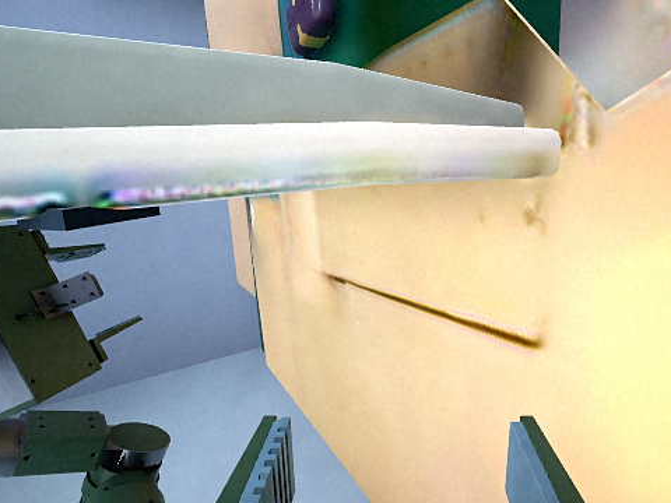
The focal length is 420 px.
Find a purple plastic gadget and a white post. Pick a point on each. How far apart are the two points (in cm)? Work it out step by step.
Purple plastic gadget: at (306, 27), depth ≈ 51.4 cm
White post: at (102, 179), depth ≈ 12.3 cm
Difference in the image plane ≈ 25.4 cm
Depth difference = 51.4 − 12.3 = 39.1 cm
Total distance = √(difference in the image plane² + depth difference²) = √(25.4² + 39.1²) = 46.6 cm
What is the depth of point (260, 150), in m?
0.145
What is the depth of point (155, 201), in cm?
13.3
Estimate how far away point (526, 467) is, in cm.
9.9
